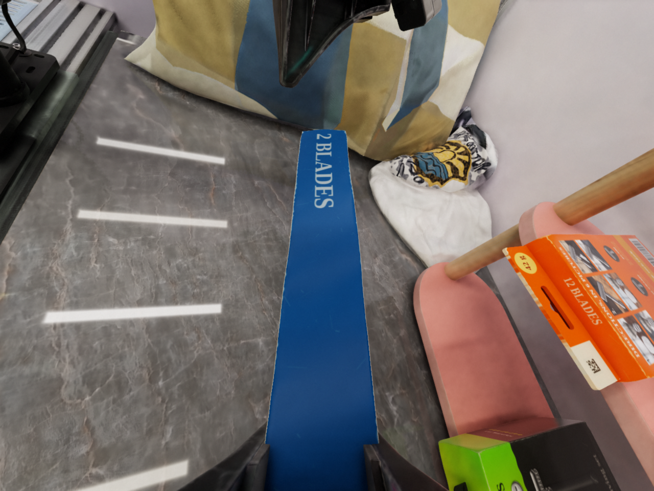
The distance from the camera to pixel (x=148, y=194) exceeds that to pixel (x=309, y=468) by 9.9 inches.
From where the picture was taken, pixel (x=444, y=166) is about 19.2 inches away.
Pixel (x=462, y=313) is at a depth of 14.6 inches.
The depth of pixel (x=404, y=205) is 18.0 inches.
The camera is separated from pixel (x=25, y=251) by 9.5 inches.
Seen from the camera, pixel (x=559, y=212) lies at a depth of 10.6 inches.
